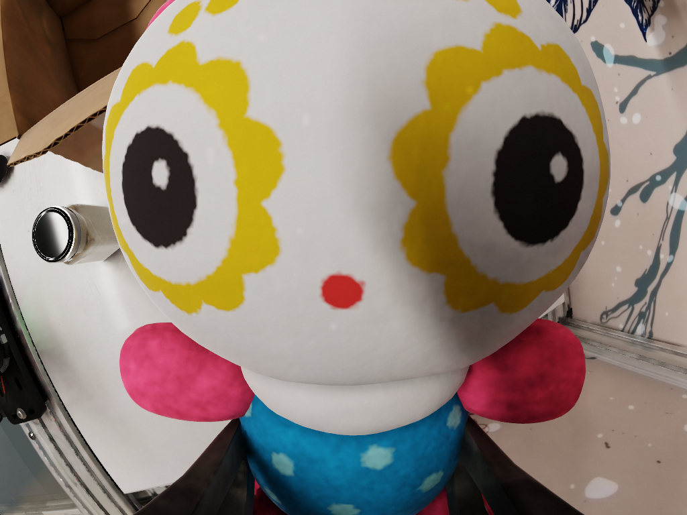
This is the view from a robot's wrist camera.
I wonder if the jar seen at [93, 247] is further away from the camera than the point at [551, 296]. Write 1 for yes and 0 for no.
Answer: 1
Judging by depth only, is the point at [164, 113] nearer to the viewer than the point at [47, 148]? Write 1 for yes and 0 for no.
Answer: 1
What depth does the camera see the point at [331, 424] at (mm)? Answer in a sentence.
Answer: From where the picture was taken, the point at [331, 424] is about 62 mm away.
What's the difference between how far the point at [436, 468] is and how far the point at [506, 163] is from the camera (mm)? Answer in a sentence.
Answer: Taking the point at [506, 163] as the reference, the point at [436, 468] is farther away by 37 mm.
For this image, determine the depth of the point at [335, 376]. Answer in mm. Answer in a sentence.
Answer: Measured from the camera, the point at [335, 376] is 56 mm away.
I'm wondering how far the jar seen at [93, 247] is from the point at [47, 148]. Answer in mm. Answer in a sentence.
Answer: The distance separating the point at [47, 148] and the jar seen at [93, 247] is roughly 147 mm.
